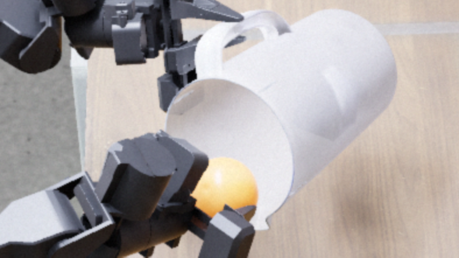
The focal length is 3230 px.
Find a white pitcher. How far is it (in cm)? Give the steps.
Location: (295, 69)
Edge pixels: (211, 28), (340, 152)
Size in pixels = sqrt((340 - 211)**2 + (152 - 28)**2) = 179 px
Real size ~ 20.1 cm
Depth = focal length * real size / size in pixels = 3230 * 20.1 / 179 = 362.7 cm
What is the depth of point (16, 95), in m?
5.052
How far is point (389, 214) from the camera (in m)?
3.687
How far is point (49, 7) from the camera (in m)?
3.498
